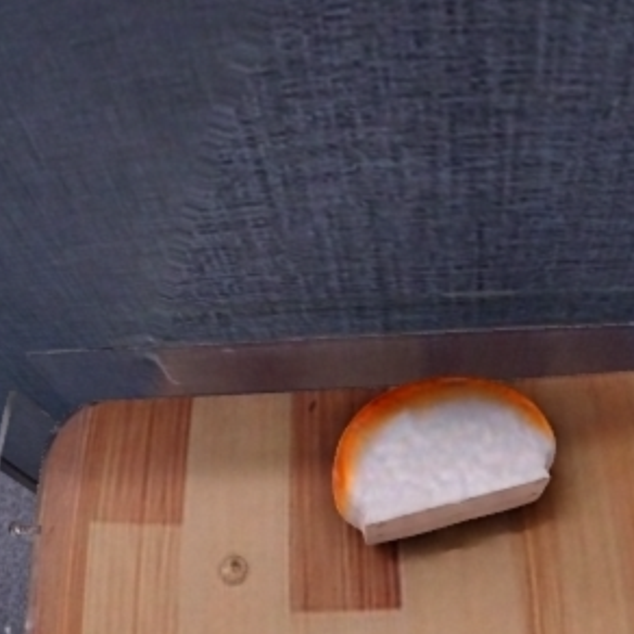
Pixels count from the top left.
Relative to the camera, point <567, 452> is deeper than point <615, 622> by 0.030 m.
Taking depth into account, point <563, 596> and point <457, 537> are 0.034 m apart.
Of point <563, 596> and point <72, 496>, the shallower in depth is point <563, 596>.
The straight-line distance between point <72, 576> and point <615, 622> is 0.154 m.
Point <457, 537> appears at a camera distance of 0.154 m.
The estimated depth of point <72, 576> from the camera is 0.159 m.
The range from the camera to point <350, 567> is 0.153 m.
